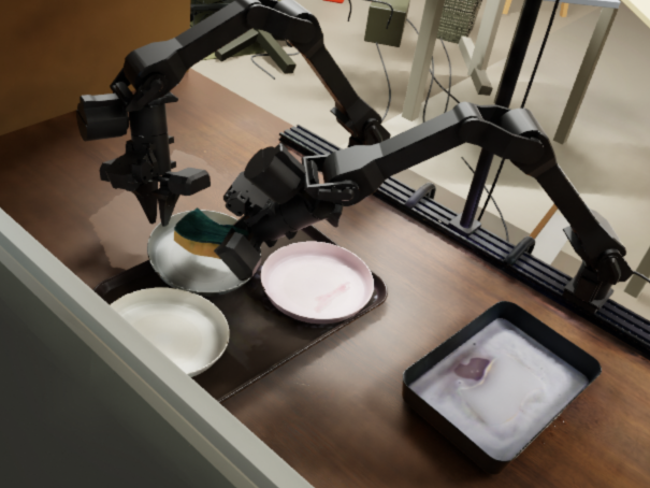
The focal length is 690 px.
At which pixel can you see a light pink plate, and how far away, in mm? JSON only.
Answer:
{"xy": [306, 268], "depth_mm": 1166}

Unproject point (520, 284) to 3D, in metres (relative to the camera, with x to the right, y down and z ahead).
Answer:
(0.342, 0.070, 1.208)

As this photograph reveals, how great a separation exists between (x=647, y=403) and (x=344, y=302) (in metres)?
0.478

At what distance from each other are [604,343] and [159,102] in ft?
2.632

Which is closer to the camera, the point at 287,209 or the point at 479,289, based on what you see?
the point at 287,209

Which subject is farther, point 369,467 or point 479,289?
point 479,289

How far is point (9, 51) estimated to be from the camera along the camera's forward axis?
1.292 m

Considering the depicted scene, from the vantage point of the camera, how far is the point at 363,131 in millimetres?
1289

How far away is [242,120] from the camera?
1528 millimetres

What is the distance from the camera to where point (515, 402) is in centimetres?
98.8

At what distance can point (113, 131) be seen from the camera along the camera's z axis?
103.0 cm

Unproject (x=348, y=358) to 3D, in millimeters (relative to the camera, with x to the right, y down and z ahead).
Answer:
(35, 171, 1031)

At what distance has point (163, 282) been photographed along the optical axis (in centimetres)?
110.6

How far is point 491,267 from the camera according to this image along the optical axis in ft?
4.051

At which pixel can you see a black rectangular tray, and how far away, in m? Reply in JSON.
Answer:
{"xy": [517, 369], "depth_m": 1.038}

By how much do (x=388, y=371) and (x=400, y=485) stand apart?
0.185m

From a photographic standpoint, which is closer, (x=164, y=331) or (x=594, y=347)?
(x=164, y=331)

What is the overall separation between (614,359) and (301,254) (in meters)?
0.533

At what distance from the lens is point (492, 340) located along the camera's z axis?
1078mm
